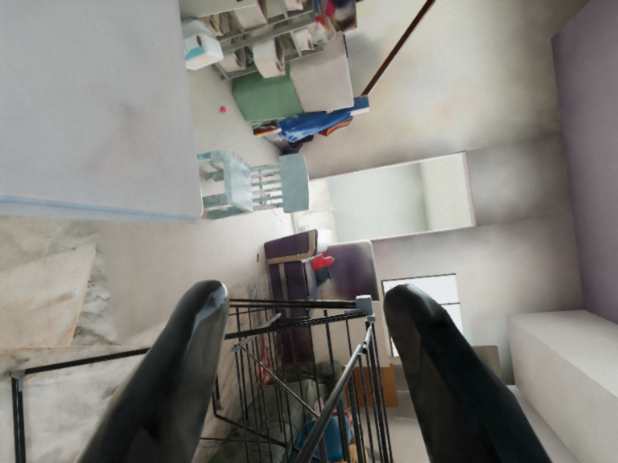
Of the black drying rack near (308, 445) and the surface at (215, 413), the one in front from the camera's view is the black drying rack near (308, 445).
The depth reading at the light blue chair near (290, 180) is 1.64 m.
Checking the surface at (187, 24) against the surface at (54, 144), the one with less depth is the surface at (54, 144).
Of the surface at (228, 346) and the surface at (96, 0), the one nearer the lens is the surface at (96, 0).
